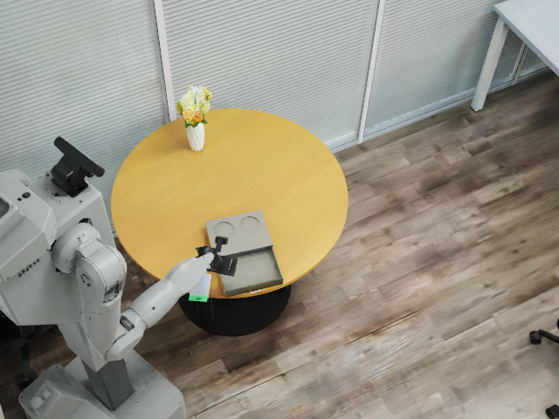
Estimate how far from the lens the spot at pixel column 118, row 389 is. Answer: Estimated at 10.0 feet.
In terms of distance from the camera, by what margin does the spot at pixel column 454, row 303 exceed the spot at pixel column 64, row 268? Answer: Approximately 5.3 feet.
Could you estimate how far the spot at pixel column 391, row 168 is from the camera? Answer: I'd say 14.1 feet.
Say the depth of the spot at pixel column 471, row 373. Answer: It's roughly 11.6 feet from the lens.
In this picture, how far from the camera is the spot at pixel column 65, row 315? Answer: Around 7.8 feet.
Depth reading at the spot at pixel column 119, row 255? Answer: Approximately 7.0 feet.
